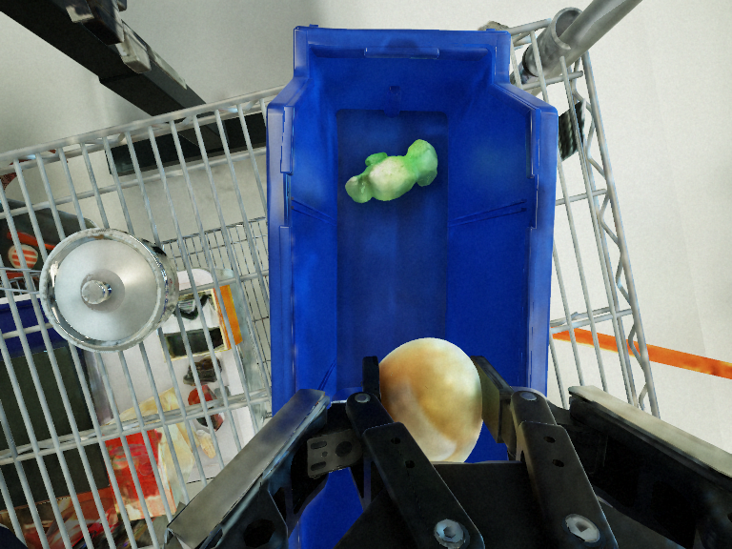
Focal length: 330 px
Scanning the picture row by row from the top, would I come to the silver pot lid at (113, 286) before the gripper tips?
yes
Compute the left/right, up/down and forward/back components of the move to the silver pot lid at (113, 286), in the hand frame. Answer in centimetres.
left: 22.6 centimeters, up: 2.3 centimeters and forward: 10.1 centimeters
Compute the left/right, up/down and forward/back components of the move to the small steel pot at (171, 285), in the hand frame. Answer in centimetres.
left: 18.9 centimeters, up: 2.1 centimeters and forward: 11.5 centimeters
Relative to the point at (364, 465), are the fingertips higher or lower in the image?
higher
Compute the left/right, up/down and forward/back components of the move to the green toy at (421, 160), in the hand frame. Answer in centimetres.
right: 1.6 centimeters, up: 12.0 centimeters and forward: 11.4 centimeters
